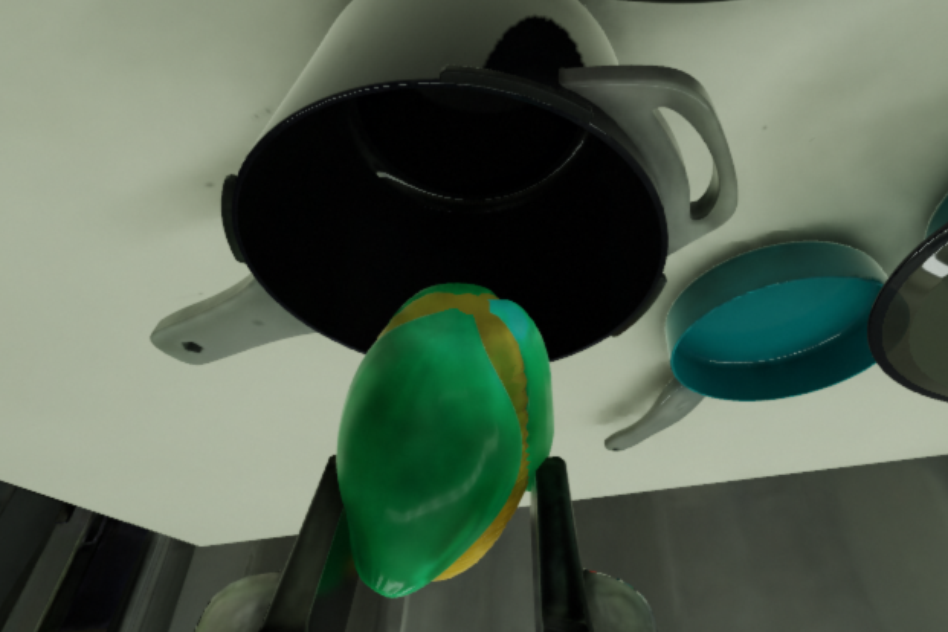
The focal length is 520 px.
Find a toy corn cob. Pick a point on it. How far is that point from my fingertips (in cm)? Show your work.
Where the fingertips would meet: pixel (448, 481), depth ~ 11.9 cm
Toy corn cob: pixel (440, 362), depth ~ 8.4 cm
Forward = object depth - fingertip depth = 8.4 - 11.9 = -3.5 cm
Right of the fingertips ~ 0.2 cm
Down from the fingertips ~ -3.2 cm
Total distance = sqrt(forward**2 + right**2 + down**2) = sqrt((-3.5)**2 + 0.2**2 + (-3.2)**2) = 4.7 cm
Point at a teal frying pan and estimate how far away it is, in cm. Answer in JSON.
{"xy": [736, 315], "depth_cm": 29.3}
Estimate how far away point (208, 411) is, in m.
0.39
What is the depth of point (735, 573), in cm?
58.3
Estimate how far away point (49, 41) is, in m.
0.18
